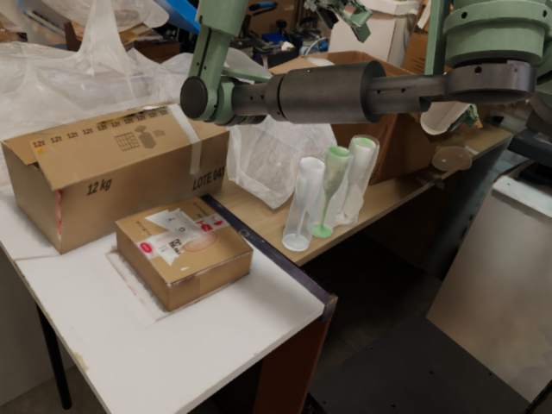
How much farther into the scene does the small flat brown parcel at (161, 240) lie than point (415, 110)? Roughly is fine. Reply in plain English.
Seen from the camera, the small flat brown parcel at (161, 240) lies further off than point (415, 110) by about 31 cm.
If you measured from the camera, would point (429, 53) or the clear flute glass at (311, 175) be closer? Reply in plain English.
Of point (429, 53) and the clear flute glass at (311, 175), nearest the camera position is point (429, 53).
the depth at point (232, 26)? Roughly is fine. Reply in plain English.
Point (232, 26) has a depth from the camera of 58 cm.
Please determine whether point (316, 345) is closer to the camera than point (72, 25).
yes
